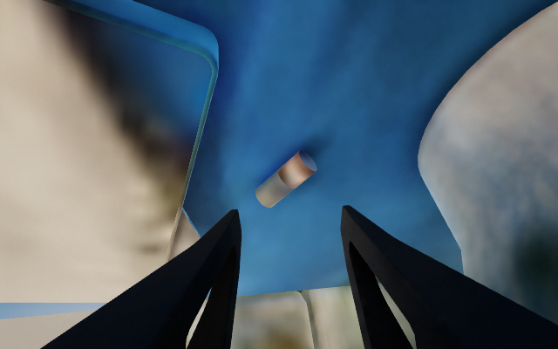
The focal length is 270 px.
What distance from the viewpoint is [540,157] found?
0.089 m

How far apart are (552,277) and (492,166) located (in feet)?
0.153

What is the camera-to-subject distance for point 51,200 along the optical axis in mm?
110

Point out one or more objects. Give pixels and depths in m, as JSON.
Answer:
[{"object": "small cylinder", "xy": [282, 177], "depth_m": 0.144}]

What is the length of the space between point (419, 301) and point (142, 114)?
9.4cm

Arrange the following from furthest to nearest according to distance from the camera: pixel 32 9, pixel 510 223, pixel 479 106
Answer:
pixel 479 106
pixel 510 223
pixel 32 9

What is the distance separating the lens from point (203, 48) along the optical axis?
0.081m

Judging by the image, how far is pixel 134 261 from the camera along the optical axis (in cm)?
15.1

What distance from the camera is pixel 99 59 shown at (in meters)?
0.077

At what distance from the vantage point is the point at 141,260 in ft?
0.496

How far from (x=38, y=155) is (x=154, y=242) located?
0.216ft

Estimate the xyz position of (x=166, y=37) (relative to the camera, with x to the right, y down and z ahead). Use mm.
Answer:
(-31, -38, 76)

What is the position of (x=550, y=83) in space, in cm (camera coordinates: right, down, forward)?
(9.3, -3.1, 9.3)

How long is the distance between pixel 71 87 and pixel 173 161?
0.127 ft

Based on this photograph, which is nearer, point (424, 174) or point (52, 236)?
point (52, 236)

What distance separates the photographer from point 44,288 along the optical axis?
0.511 ft

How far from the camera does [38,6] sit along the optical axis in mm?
67

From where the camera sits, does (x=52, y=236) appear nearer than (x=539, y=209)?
No
